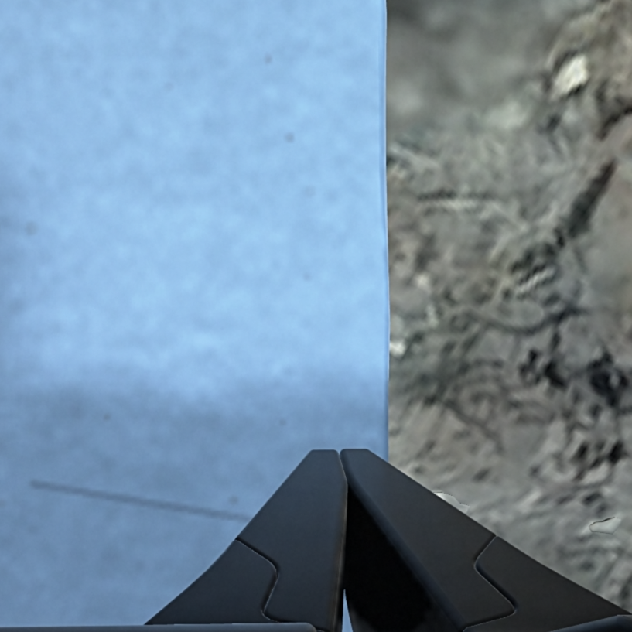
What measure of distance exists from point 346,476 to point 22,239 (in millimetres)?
92

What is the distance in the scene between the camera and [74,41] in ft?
0.497

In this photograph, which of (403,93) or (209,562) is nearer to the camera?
(209,562)

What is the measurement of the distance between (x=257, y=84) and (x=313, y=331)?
52mm

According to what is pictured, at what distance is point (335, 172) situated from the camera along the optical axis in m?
0.154

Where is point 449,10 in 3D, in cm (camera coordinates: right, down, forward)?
(6.3, -14.5, 35.7)

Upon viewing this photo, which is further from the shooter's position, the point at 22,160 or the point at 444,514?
the point at 22,160

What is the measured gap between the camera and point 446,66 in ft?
1.175

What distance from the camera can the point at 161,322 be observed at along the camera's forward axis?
0.153m

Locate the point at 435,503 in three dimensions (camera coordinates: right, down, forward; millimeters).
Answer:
(14, 21, 83)

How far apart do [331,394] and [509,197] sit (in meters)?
0.243

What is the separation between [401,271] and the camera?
365 millimetres

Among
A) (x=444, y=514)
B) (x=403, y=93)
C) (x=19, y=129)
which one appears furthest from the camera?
(x=403, y=93)

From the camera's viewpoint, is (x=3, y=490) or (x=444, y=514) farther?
(x=3, y=490)

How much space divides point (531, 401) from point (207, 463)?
0.242 m

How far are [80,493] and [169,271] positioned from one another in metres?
0.050

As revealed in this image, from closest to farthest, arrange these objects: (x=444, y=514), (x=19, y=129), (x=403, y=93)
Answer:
1. (x=444, y=514)
2. (x=19, y=129)
3. (x=403, y=93)

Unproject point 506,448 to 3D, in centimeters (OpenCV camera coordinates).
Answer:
(9.1, 6.3, 35.6)

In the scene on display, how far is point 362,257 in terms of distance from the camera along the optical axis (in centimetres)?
15.5

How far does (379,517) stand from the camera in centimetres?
8.0

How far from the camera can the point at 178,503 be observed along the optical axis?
15.3 centimetres

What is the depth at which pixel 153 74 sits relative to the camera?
15.2 centimetres
